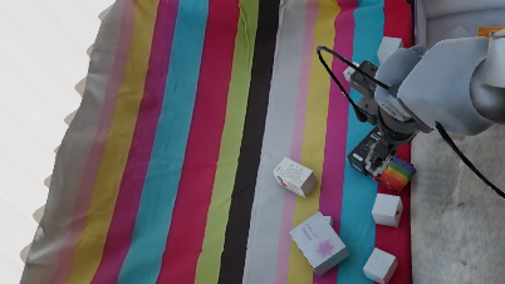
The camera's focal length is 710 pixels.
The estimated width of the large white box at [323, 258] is 0.07m.
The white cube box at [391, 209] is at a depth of 1.22m.
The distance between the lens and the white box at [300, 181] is 1.29m.
